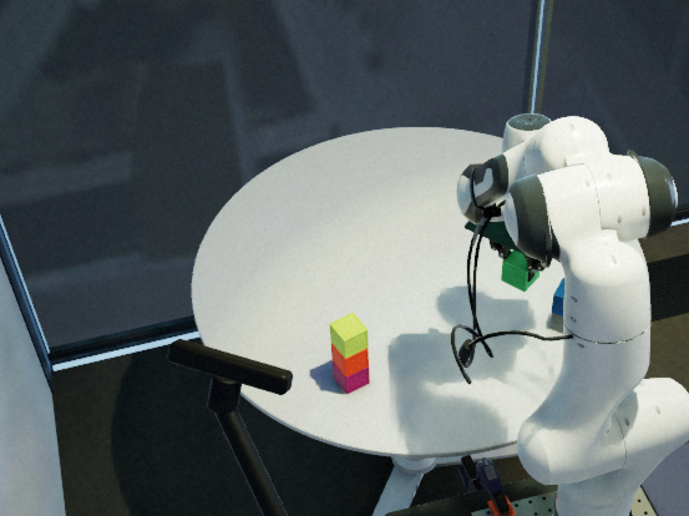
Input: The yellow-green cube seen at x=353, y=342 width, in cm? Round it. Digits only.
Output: 7
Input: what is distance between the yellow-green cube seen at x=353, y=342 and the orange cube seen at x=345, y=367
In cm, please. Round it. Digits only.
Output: 6
